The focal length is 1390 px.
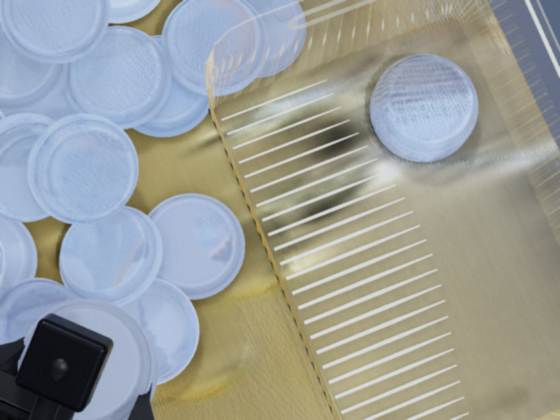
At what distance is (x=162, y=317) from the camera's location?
1.083 metres

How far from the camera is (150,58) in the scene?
1.084 m

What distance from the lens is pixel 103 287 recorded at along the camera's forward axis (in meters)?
1.050

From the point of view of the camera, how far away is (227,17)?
108.8 centimetres

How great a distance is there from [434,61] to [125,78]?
9.53 inches

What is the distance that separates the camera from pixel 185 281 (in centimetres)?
107.4

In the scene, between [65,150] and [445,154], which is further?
[445,154]

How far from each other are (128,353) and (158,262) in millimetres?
203

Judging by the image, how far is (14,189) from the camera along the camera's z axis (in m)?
1.046

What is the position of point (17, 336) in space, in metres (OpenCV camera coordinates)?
(-0.192, 0.092, 1.017)

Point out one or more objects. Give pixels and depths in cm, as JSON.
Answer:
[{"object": "white lid", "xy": [175, 119], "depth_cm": 109.5}]

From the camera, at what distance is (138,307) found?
108.4 centimetres

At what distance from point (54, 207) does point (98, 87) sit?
4.19 inches

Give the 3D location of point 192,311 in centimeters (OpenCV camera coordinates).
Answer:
(-6.8, 7.9, 107.4)

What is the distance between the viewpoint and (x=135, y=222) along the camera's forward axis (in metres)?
1.062

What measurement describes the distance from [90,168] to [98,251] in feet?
0.224

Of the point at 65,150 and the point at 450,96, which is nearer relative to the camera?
the point at 65,150
